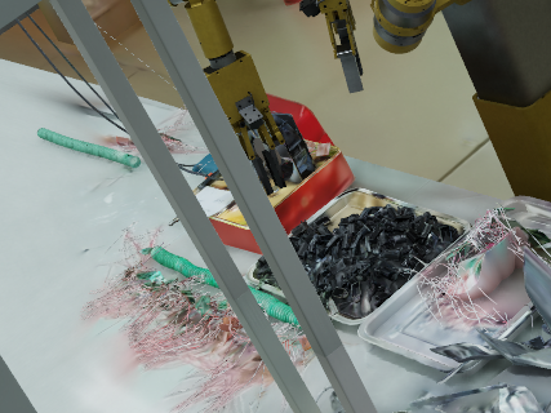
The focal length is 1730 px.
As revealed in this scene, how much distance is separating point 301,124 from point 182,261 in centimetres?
109.6

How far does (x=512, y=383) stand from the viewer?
2324 mm

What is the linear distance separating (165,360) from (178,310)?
140 millimetres

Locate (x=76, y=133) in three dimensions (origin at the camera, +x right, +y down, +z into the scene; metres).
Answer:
(-0.429, -0.157, 3.743)

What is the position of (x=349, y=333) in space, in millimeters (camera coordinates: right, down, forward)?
(111, 192, 2625)

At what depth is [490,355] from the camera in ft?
7.77

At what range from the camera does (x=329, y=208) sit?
9.641 feet

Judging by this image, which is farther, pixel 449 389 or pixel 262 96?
pixel 262 96

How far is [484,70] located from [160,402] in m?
0.84

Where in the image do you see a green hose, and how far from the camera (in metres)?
(65, 140), 3.681 metres

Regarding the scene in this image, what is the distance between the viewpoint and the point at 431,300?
259.4cm

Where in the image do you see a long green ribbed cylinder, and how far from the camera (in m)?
[178,262], 2.997 m

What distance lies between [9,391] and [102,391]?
133.2 cm

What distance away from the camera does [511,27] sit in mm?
2952

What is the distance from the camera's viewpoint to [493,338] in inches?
93.44

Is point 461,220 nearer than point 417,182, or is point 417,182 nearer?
point 461,220

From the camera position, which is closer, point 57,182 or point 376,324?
point 376,324

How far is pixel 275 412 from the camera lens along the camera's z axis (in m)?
2.54

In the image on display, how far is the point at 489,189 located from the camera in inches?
170.80
